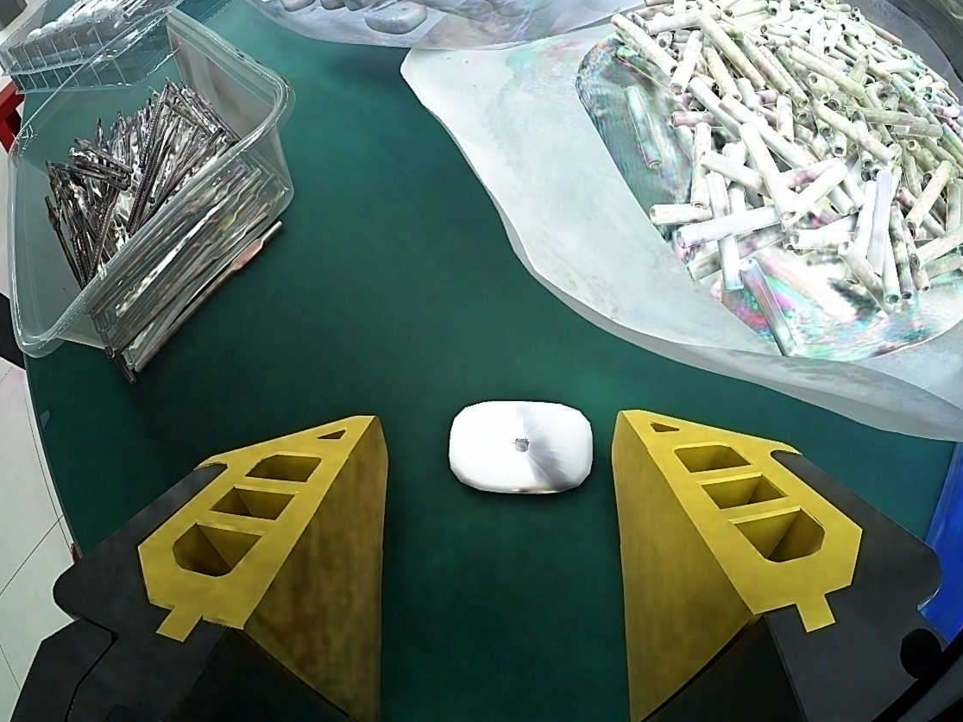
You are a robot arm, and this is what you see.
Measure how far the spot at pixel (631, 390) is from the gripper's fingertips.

~4.5 centimeters.

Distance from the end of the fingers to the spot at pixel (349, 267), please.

~7.6 centimeters.

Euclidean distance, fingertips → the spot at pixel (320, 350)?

~6.3 centimeters.

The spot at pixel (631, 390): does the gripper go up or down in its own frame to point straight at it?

Down.

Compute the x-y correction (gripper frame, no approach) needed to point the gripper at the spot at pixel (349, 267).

Left 4.7 centimeters, up 1.0 centimeters.

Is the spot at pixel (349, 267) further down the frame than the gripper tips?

No.

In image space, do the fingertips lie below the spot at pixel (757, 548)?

No.

